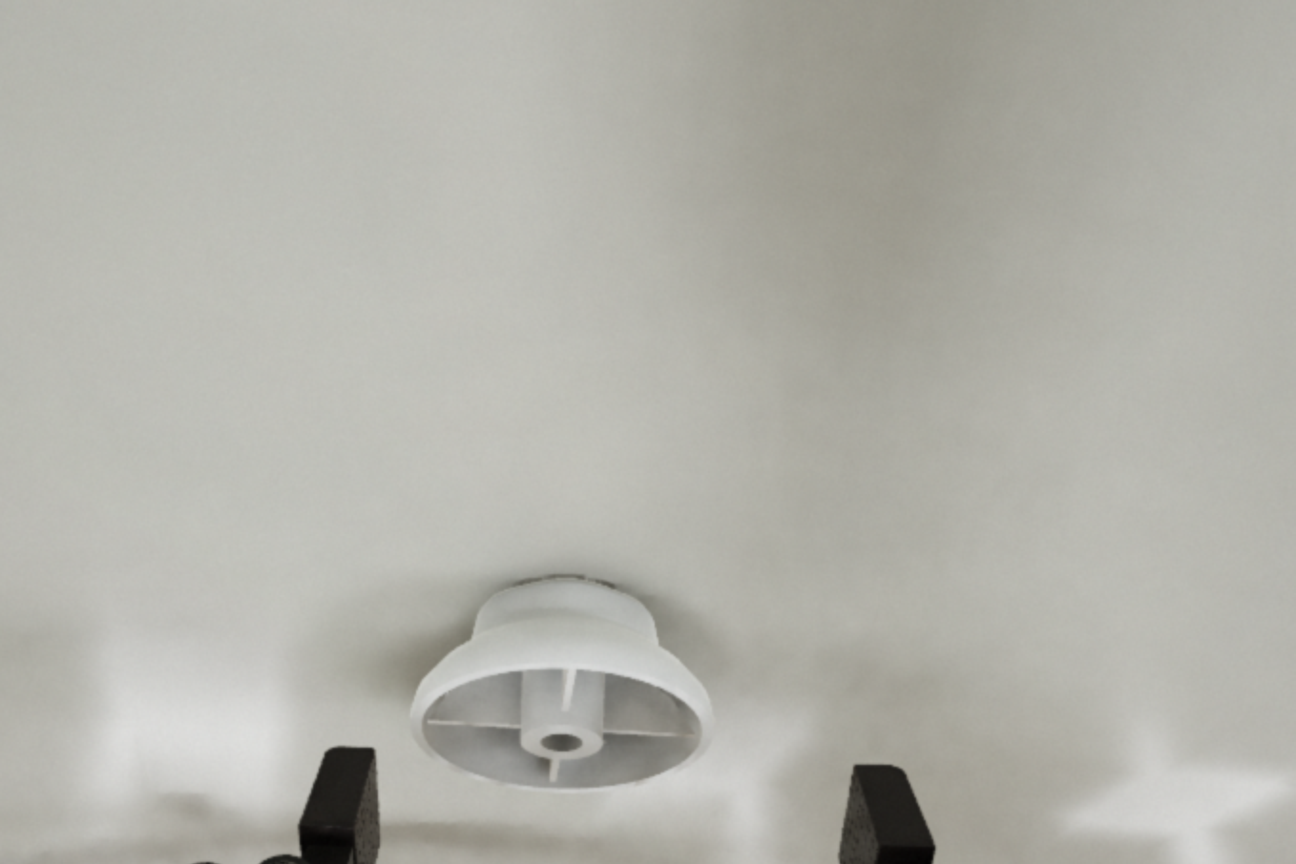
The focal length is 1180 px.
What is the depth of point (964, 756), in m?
0.254
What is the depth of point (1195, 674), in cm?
22.2
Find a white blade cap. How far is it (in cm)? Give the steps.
Location: (586, 704)
Opposite edges: (420, 685), (702, 685)
Size in the image = 702 - 420 = 282 px
Physical size ≈ 4.5 cm
Depth = focal length * physical size / size in the image = 1180 * 4.5 / 282 = 18.8 cm
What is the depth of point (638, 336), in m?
0.152
